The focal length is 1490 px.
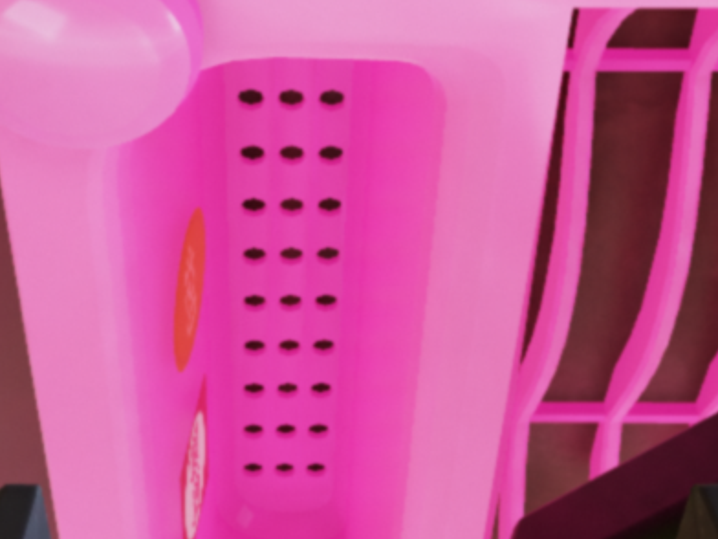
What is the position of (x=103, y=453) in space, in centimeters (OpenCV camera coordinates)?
(-4.0, 2.9, 23.3)

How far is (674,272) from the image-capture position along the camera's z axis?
274 mm

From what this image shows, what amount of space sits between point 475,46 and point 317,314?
0.421 feet

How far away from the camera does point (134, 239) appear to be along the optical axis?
0.684 feet

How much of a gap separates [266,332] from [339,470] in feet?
0.146

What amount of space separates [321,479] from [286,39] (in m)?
0.177

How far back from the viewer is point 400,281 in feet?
0.761

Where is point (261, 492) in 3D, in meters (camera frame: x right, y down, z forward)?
(-0.022, 0.050, 0.339)

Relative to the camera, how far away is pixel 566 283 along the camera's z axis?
274 millimetres

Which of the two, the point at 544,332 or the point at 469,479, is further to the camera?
the point at 544,332

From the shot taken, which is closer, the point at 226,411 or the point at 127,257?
the point at 127,257

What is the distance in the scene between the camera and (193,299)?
256mm

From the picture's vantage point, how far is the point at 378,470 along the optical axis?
0.901 ft

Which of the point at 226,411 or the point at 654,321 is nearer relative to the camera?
the point at 654,321

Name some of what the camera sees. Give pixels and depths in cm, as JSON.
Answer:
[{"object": "pink plastic rack", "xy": [76, 76], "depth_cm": 16.8}]

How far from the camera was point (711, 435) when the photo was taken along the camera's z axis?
0.581ft

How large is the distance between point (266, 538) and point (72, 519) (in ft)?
0.340

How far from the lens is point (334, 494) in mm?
339
